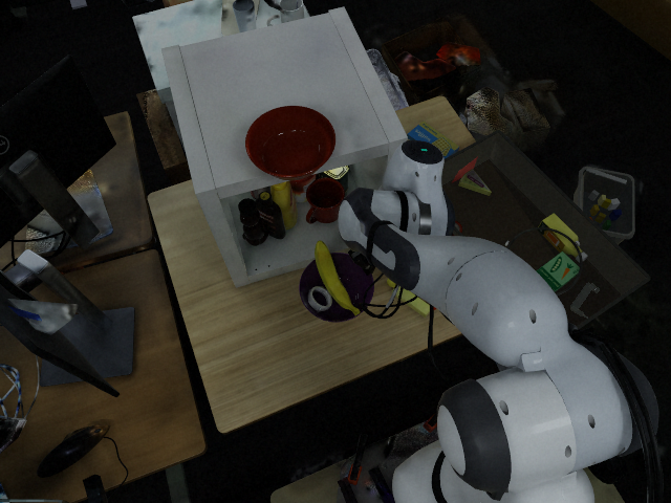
Input: I'd like the distance from the camera to the spot at (x=74, y=443). I need it in m. Answer in a sentence.
Output: From the lens, the spot at (x=74, y=443) is about 1.26m away.
Input: From this vantage point, how far off is the computer mouse at (x=51, y=463)? I need it in m. Answer in a sentence.
Output: From where the picture was taken, the computer mouse at (x=51, y=463) is about 1.27m away.
Input: Is the spot at (x=287, y=463) in front of the yellow banana at (x=337, y=292), as seen from the camera? Return a boolean.
Output: false
Input: For this image, determine the depth of the red mug at (x=322, y=210). I need it in m. Answer in a sentence.
Output: The red mug at (x=322, y=210) is at a depth of 1.32m.
Input: what depth is the desk monitor at (x=71, y=345) at
I need it in m. Answer in a sentence.
Output: The depth of the desk monitor at (x=71, y=345) is 1.13m.
Input: depth from camera for the spot at (x=1, y=398)
I need it in m. Answer in a sentence.
Output: The spot at (x=1, y=398) is at a depth of 1.37m.
Input: What distance separates the yellow banana at (x=337, y=292) from the desk monitor at (x=71, y=345)? I need it in m. Reply in plain English.
Output: Straight-line distance, the yellow banana at (x=337, y=292) to the desk monitor at (x=71, y=345): 0.56m.
